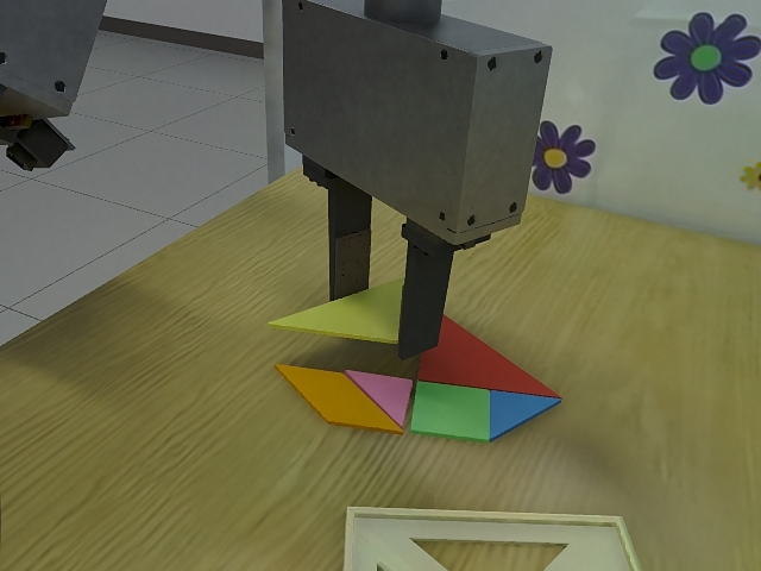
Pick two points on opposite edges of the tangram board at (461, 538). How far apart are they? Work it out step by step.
Physical size ≈ 12.9 cm
Opposite edges: (344, 538), (629, 538)
Size in the image = 629 − 344 = 285 px
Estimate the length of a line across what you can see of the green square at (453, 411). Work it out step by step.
Physical size ≈ 4.2 cm
Opposite edges: (413, 407), (489, 416)
Size in the image = √((489 − 413)² + (416 − 407)²) = 77 px
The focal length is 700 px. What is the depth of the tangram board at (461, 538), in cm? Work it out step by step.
Distance = focal length × physical size / size in the image = 700 × 12.9 / 285 = 31.7 cm
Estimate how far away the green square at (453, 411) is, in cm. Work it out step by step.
Distance = focal length × physical size / size in the image = 700 × 4.2 / 77 = 38.2 cm
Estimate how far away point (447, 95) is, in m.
0.29
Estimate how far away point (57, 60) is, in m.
0.32
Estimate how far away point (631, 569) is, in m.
0.31
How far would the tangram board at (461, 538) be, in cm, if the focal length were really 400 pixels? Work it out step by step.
Distance = focal length × physical size / size in the image = 400 × 12.9 / 285 = 18.1 cm
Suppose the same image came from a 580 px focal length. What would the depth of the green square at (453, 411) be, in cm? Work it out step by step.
Distance = focal length × physical size / size in the image = 580 × 4.2 / 77 = 31.6 cm
